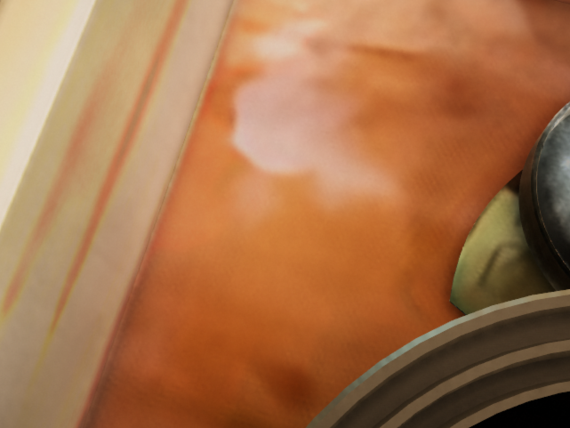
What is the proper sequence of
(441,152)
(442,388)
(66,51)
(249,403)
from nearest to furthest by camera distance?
(442,388), (66,51), (249,403), (441,152)

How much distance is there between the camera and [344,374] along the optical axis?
26.4cm

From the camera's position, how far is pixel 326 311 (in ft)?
0.887

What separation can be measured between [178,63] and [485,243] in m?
0.119

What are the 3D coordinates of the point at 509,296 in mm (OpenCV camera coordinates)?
(75, 27, 263)

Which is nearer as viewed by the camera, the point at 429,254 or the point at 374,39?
the point at 429,254

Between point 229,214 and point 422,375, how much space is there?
18.9 cm

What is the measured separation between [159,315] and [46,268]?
0.086 meters

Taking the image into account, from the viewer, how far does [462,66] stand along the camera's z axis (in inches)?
11.70

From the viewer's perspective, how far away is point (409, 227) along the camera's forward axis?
279mm

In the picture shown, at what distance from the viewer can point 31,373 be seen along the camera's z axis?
0.197m

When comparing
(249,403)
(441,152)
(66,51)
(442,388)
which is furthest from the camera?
(441,152)

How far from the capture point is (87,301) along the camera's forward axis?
22.6 cm

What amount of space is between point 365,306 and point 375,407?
178 millimetres

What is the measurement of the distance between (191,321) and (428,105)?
0.117 meters

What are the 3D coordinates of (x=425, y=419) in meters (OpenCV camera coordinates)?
(0.017, 0.025, 0.096)

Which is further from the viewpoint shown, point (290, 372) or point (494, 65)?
point (494, 65)

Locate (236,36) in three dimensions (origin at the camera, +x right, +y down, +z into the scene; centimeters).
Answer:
(-1.9, -6.7, 30.0)

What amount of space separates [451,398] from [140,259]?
0.624ft

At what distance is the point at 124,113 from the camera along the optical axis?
0.697 feet

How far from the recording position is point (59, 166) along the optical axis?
0.177 m

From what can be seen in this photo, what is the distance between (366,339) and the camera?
0.878 feet

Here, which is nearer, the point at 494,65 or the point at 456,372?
the point at 456,372
